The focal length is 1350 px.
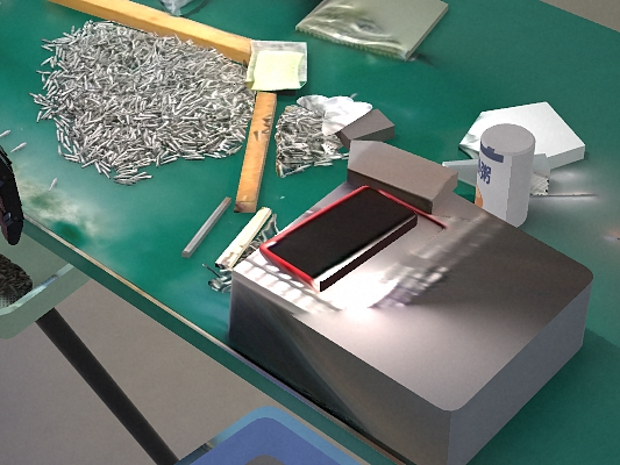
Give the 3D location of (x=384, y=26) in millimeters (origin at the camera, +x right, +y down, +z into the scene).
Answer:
(112, -312, 2041)

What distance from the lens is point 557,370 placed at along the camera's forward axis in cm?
148.9

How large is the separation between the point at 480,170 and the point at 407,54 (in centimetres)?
38.8

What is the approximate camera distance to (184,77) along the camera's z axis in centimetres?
191.5

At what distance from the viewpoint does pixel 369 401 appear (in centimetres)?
139.2

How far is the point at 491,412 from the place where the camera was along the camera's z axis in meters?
1.383

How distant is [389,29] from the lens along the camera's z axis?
2.033m

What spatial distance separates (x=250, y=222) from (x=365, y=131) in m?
0.229

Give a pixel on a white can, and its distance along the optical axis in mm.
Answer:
(499, 176), 1628 mm

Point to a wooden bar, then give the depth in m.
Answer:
[255,158], 1.772 m

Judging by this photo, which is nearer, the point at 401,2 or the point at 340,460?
the point at 340,460

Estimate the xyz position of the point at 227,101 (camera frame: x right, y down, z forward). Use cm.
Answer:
(-11.5, -18.3, 188.4)

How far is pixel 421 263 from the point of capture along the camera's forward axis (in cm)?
148.1

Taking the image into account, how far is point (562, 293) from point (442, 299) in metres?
0.128

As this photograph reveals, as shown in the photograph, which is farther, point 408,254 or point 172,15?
point 172,15

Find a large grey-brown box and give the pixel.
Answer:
[451, 307]

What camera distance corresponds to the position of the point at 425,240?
1.511 m

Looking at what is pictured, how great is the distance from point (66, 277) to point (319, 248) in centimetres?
42.4

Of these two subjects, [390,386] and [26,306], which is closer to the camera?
[390,386]

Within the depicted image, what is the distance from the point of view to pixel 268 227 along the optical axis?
5.529 ft

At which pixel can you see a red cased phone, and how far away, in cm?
(301, 256), 147.0 cm
